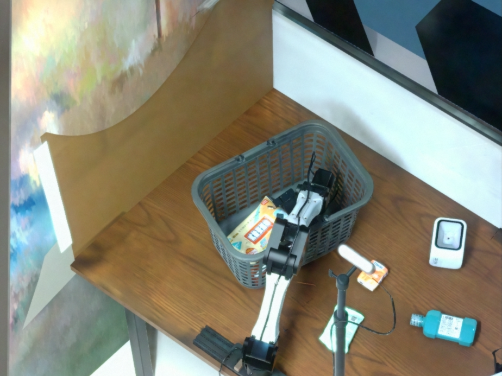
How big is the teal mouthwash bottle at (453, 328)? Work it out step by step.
Real size: about 14.2 cm
Opposite edges: (422, 321), (474, 333)
Size in the image = sqrt((474 - 422)^2 + (333 - 321)^2) = 53 px
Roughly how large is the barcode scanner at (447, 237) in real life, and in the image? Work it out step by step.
Real size: about 13.7 cm
Opposite edges: (444, 267), (450, 218)
Size in the image = sqrt((450 - 444)^2 + (267 - 218)^2) = 49 px
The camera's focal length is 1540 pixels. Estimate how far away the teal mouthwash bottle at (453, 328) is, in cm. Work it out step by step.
Depth = focal length * real size / size in the image = 1540 * 14.2 / 53 = 412.6 cm
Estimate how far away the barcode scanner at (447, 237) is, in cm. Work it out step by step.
Depth = focal length * real size / size in the image = 1540 * 13.7 / 49 = 430.6 cm
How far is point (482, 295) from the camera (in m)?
4.184
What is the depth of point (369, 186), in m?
4.038
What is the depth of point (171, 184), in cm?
438.6
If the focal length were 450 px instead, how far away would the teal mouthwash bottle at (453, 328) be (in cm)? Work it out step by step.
Depth = focal length * real size / size in the image = 450 * 14.2 / 53 = 120.6 cm
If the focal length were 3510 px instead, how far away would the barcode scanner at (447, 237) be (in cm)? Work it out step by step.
Depth = focal length * real size / size in the image = 3510 * 13.7 / 49 = 981.4 cm
